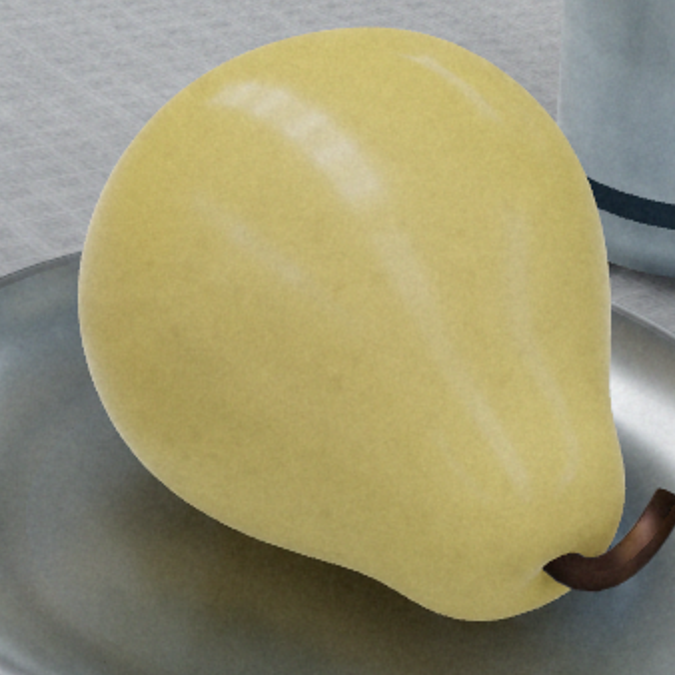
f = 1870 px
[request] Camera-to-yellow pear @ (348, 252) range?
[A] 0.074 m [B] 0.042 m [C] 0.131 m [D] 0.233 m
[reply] [D] 0.233 m
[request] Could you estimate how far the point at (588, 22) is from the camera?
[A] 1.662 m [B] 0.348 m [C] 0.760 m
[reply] [B] 0.348 m
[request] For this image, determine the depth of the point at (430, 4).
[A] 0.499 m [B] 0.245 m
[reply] [A] 0.499 m
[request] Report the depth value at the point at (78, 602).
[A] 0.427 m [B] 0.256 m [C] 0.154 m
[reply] [B] 0.256 m
